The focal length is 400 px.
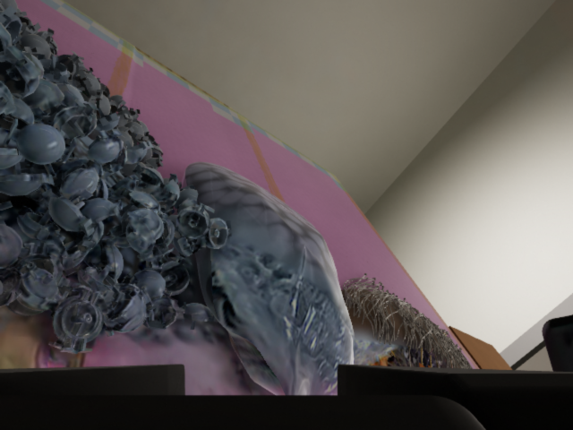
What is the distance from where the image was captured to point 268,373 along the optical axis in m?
0.248

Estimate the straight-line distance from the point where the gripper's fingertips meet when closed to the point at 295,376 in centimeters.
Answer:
13.7

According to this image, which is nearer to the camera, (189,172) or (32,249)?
(32,249)

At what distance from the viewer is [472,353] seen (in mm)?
640

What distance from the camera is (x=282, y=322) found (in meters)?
0.266

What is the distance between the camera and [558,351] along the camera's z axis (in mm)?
234

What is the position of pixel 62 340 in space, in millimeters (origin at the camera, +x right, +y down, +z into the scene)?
(-113, 63, 202)

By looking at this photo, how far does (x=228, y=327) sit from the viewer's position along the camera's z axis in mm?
271

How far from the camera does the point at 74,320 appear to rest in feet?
0.692

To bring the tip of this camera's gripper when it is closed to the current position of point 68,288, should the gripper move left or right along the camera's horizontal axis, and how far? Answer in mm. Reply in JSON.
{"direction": "left", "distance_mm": 110}

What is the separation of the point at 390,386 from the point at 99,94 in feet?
1.350

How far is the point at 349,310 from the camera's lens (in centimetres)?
44.0

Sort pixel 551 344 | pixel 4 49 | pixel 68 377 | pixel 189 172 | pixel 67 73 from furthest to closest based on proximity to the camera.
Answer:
pixel 189 172 > pixel 67 73 > pixel 551 344 > pixel 4 49 > pixel 68 377

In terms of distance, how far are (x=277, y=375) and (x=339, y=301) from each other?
0.324 feet

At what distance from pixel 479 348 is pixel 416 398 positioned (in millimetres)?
749

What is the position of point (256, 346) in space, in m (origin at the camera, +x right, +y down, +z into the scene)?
(-0.019, 0.085, 0.259)

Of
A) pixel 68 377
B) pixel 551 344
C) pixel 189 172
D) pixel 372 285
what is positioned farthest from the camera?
pixel 372 285

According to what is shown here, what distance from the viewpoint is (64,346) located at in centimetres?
20.7

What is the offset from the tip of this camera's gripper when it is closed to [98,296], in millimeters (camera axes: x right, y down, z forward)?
(-96, -5, 107)

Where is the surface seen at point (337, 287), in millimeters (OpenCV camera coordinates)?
(43, 61, 340)

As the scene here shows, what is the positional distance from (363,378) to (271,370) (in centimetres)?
17.7

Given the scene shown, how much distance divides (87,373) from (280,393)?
198 millimetres

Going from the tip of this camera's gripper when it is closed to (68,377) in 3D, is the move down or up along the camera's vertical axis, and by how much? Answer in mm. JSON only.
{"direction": "up", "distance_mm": 26}

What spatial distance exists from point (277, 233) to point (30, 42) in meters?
0.254

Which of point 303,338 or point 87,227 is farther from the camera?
point 303,338

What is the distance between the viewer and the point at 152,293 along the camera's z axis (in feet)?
0.858

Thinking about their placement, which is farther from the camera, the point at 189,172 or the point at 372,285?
the point at 372,285
